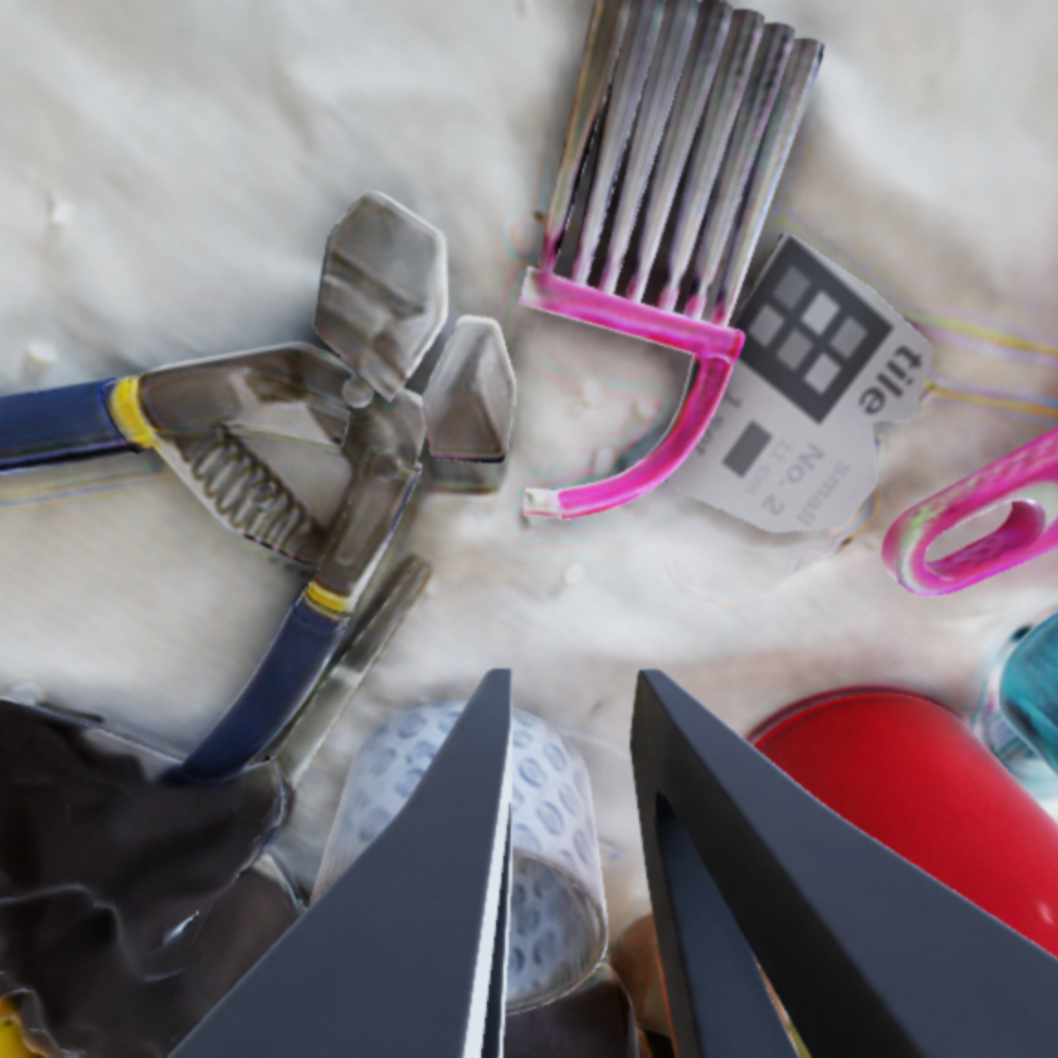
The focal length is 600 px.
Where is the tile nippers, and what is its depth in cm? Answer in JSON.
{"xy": [327, 471], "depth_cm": 14.9}
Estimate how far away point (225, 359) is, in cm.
13.7
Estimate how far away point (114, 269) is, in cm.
13.9
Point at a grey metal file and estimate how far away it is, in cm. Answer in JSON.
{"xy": [329, 697], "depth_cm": 19.0}
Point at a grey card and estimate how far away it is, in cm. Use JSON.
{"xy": [818, 438], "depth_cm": 15.3}
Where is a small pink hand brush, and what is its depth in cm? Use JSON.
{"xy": [766, 92], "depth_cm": 11.5}
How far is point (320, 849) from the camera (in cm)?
23.3
